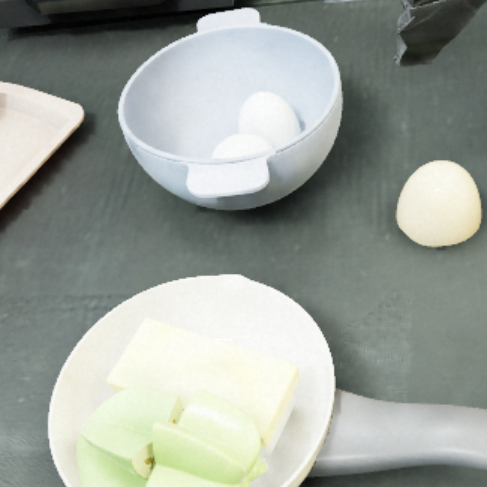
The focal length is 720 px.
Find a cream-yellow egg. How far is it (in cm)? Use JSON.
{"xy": [426, 213], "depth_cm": 35.0}
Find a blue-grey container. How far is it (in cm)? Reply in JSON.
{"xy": [219, 78], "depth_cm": 43.6}
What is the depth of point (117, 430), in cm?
26.7
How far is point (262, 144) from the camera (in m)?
0.386
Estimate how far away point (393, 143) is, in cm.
41.6
